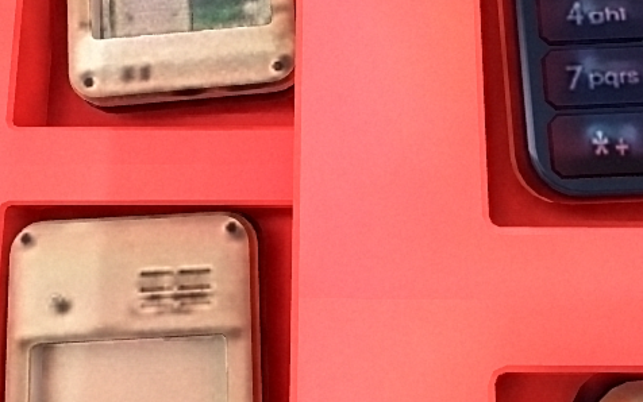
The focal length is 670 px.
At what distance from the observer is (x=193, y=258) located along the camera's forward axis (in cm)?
13.3

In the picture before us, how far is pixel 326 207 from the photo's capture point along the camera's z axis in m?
0.075

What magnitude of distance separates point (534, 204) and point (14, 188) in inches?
3.93

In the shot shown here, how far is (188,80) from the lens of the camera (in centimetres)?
13.5

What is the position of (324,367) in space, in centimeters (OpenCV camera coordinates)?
(0.1, 1.8, 7.4)

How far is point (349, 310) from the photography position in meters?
0.074

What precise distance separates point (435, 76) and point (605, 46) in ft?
0.071

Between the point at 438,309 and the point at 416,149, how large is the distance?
0.018m

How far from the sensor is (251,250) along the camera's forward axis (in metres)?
0.134

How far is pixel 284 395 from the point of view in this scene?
14.5 cm

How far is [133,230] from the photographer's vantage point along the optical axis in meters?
0.134

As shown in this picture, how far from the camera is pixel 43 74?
0.149 meters

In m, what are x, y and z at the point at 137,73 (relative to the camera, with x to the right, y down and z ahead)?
(-0.037, -0.026, 0.136)

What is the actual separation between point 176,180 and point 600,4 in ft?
0.282

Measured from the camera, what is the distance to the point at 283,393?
145mm

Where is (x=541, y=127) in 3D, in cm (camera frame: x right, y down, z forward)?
(2.6, -0.9, 7.8)
